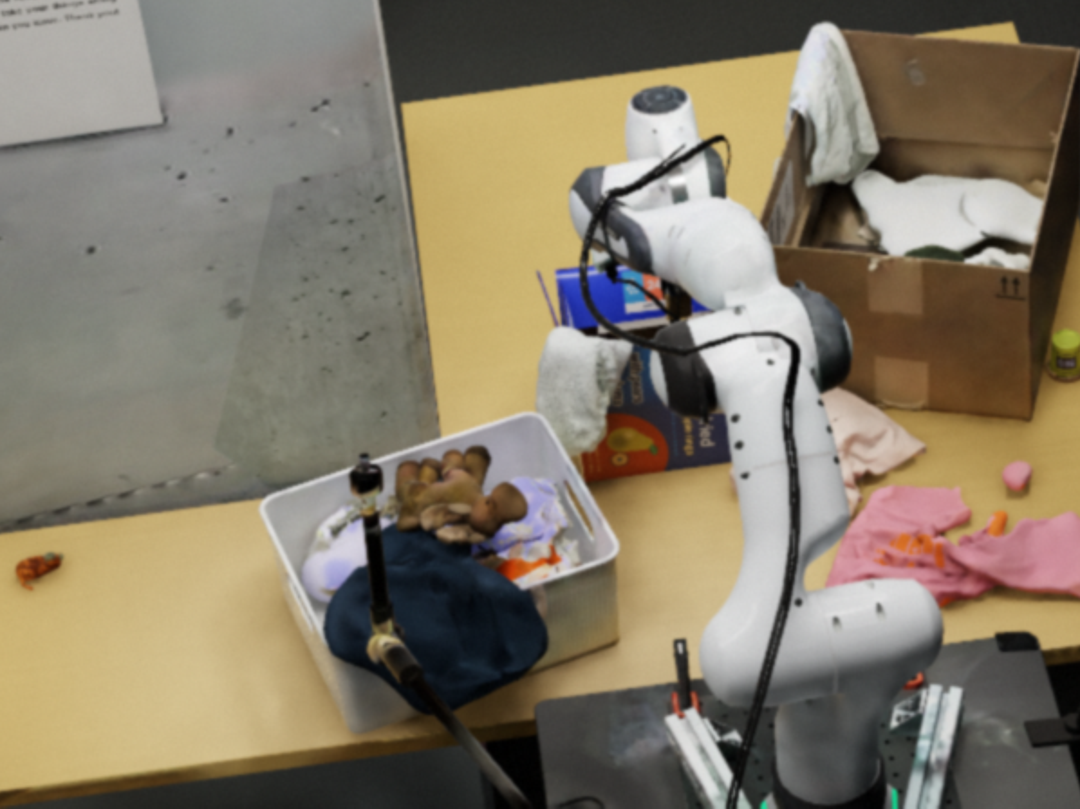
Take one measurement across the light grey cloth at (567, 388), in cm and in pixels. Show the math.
Actual span ≈ 9.8 cm
Edge pixels: (538, 380), (610, 402)
Span in pixels = √((610 − 538)² + (402 − 380)²) = 75 px
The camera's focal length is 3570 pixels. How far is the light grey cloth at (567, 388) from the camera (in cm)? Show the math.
Depth = focal length × actual span / span in pixels = 3570 × 9.8 / 75 = 466.5 cm
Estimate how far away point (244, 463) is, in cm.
464.5
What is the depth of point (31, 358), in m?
4.490
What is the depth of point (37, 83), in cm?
420.7
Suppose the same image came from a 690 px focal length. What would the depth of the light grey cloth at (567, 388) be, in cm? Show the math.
Depth = focal length × actual span / span in pixels = 690 × 9.8 / 75 = 90.2 cm
